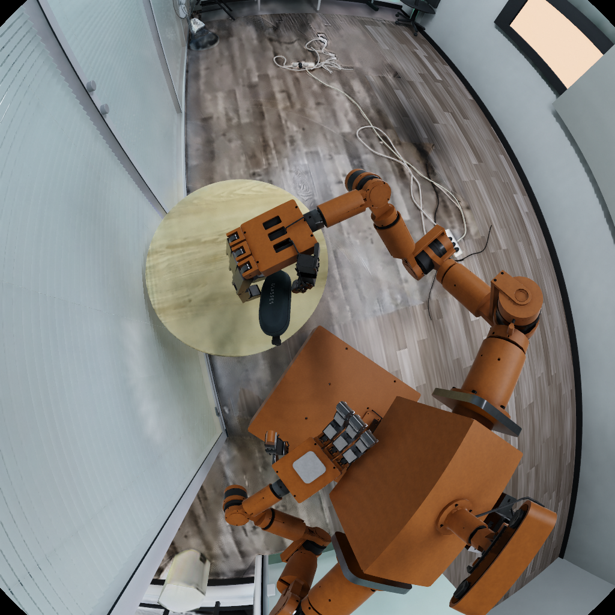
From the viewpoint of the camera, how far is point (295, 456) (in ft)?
2.002

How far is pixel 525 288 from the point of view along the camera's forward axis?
0.434 metres

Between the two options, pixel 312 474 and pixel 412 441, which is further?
pixel 312 474

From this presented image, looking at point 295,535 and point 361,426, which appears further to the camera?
point 295,535

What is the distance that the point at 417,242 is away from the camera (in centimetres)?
73.7

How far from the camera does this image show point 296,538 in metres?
0.617

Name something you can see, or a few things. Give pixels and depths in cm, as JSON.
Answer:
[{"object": "off-white container", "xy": [190, 597], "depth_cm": 87.8}, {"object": "black glasses case", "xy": [275, 283], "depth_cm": 65.0}]

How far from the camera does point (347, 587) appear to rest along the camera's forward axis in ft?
1.107

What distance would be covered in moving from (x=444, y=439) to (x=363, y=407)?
35.35 inches

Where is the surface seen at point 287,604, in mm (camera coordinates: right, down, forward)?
(-39, 594, 352)

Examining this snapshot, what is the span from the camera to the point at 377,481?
1.526 feet

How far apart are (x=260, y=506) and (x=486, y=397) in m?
0.543

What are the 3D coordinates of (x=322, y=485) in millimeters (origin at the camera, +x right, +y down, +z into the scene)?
(33, 403, 563)

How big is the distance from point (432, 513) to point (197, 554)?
5.847ft

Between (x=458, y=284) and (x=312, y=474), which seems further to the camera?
(x=458, y=284)

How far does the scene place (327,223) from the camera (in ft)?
1.788

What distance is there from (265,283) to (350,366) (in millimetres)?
750

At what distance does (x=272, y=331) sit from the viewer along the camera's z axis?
60.0 cm
